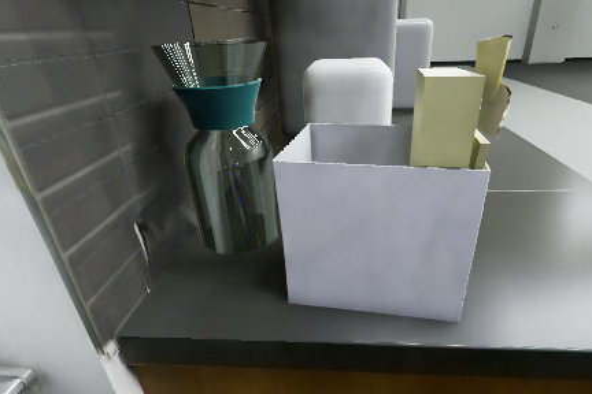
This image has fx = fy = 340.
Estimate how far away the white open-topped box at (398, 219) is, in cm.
27.3
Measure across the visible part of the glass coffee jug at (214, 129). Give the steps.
Physical size ≈ 23.2 cm
Edges: (208, 42), (224, 255)
Size in the image = √((224 − 208)² + (255 − 42)²) = 214 px
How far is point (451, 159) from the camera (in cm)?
24.1
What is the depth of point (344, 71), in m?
0.538
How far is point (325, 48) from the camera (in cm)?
72.2
